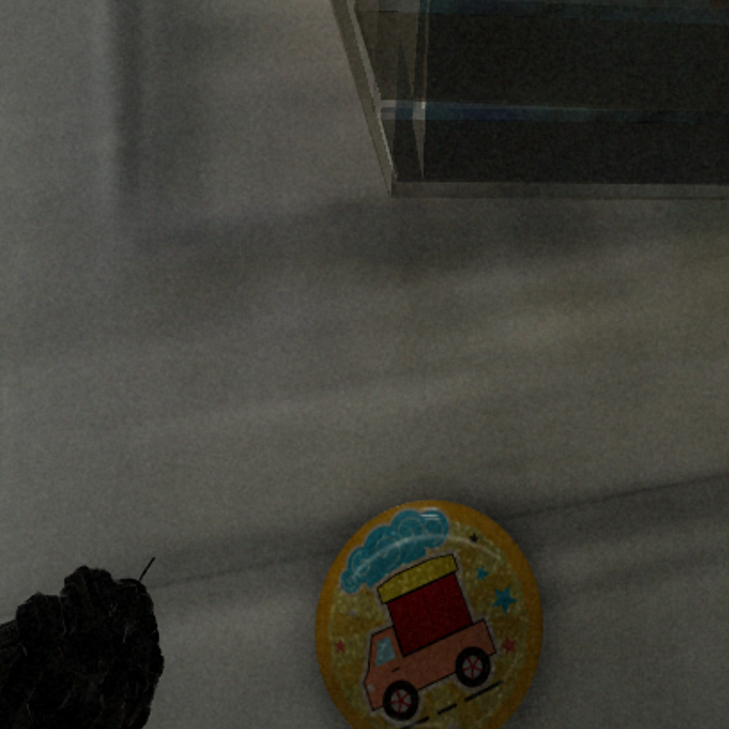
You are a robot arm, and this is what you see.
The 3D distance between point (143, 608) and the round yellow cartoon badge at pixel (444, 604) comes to 6.3 centimetres.
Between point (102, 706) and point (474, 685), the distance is 7.1 centimetres.
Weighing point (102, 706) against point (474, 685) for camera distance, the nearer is point (102, 706).
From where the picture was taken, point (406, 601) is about 13.1 centimetres away.
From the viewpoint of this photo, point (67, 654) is 7.2 centimetres away.
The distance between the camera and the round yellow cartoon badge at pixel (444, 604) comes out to 13.0 centimetres.
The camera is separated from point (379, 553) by 13.4 centimetres.
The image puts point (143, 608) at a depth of 8.4 centimetres.
